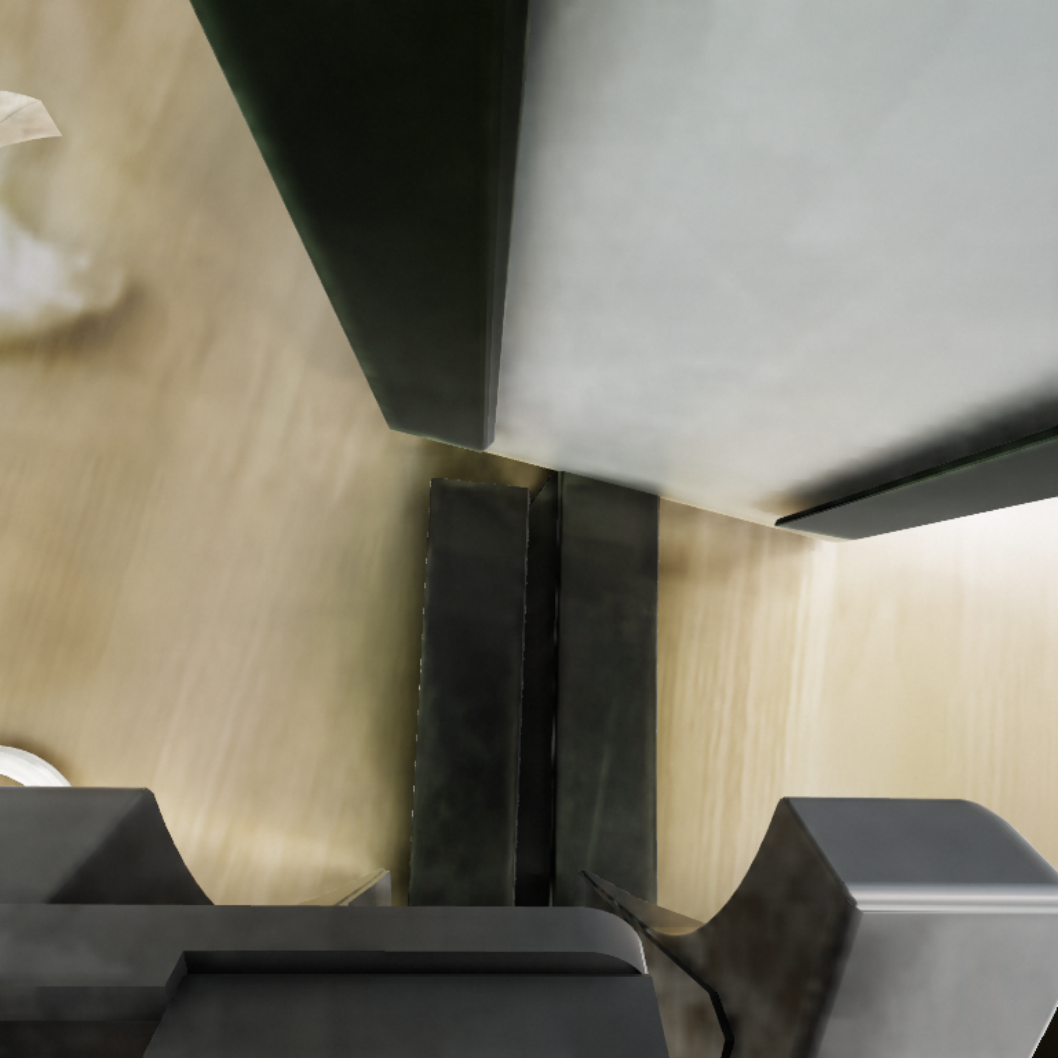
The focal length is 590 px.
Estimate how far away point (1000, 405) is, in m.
0.085
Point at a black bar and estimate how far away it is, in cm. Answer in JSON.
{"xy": [491, 787], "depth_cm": 14.7}
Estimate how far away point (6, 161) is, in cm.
17.7
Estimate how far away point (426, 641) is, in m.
0.152
